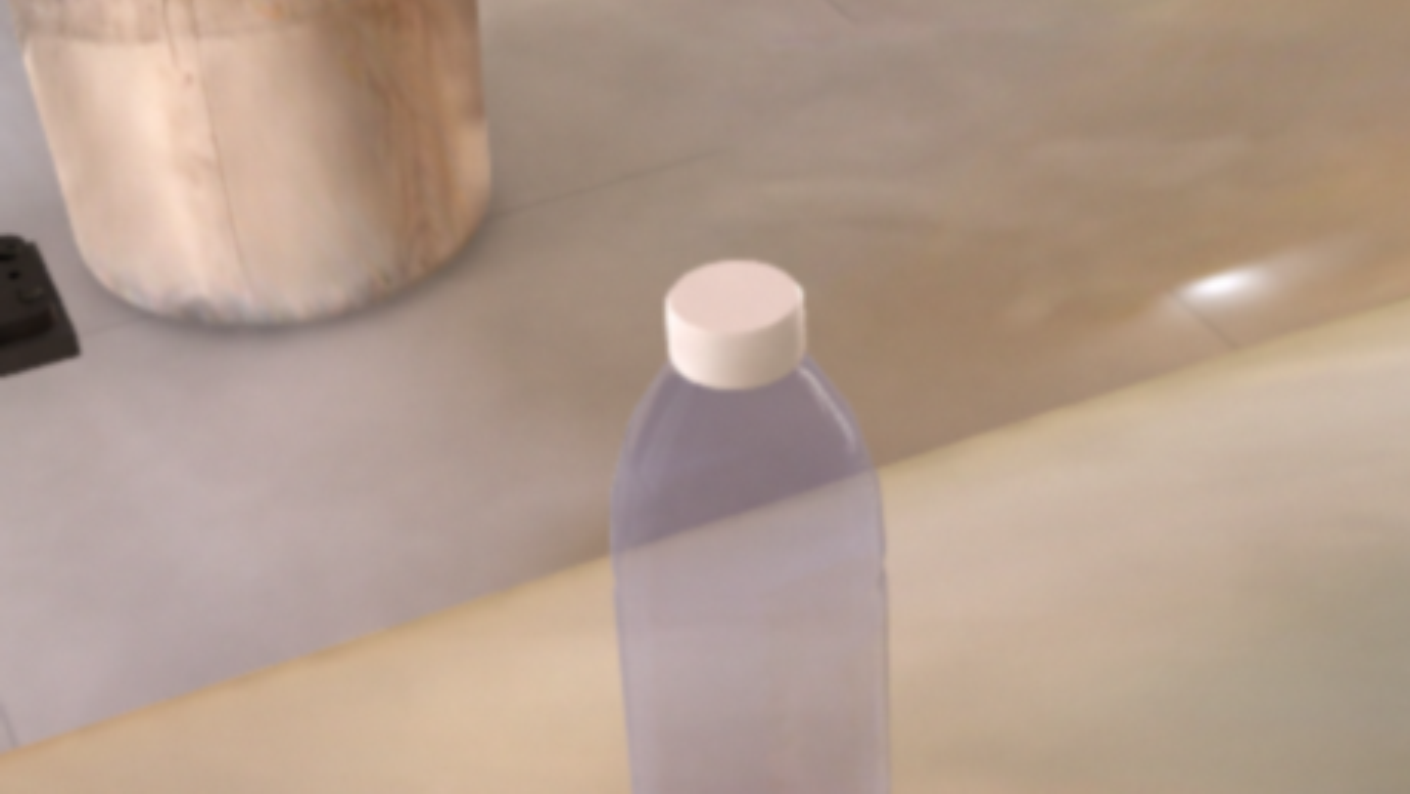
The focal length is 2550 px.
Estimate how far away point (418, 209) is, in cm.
174.6
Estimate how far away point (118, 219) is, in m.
1.716
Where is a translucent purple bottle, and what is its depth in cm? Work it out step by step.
Pixel: (709, 470)
Edge pixels: (613, 575), (885, 571)
Span in the image = √((885 - 613)² + (575 - 571)²) = 272 px
Actual span ≈ 6.2 cm
Distance = focal length × actual span / span in the image = 2550 × 6.2 / 272 = 58.1 cm
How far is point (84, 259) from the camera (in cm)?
180.0
